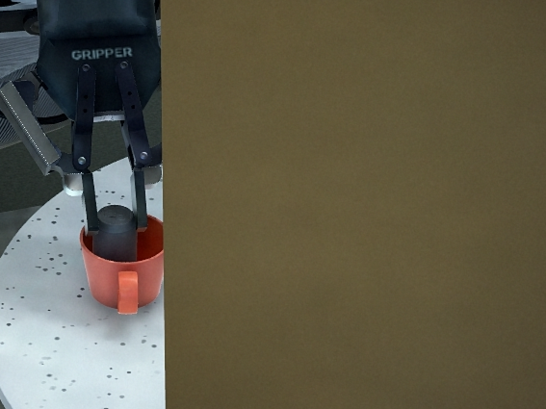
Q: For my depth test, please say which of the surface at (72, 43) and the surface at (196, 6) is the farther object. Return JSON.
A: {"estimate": "surface at (72, 43)"}
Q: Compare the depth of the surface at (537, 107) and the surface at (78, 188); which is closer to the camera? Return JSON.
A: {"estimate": "surface at (537, 107)"}
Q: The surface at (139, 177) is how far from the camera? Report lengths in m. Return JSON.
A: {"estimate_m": 1.58}
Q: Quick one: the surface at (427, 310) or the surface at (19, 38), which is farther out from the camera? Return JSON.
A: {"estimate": "surface at (19, 38)"}
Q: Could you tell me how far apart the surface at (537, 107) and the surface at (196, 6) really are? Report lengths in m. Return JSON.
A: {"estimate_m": 0.18}
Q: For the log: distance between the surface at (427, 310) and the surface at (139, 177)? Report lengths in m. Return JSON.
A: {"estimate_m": 0.29}
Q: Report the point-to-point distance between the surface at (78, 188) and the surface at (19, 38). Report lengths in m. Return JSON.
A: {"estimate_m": 0.48}
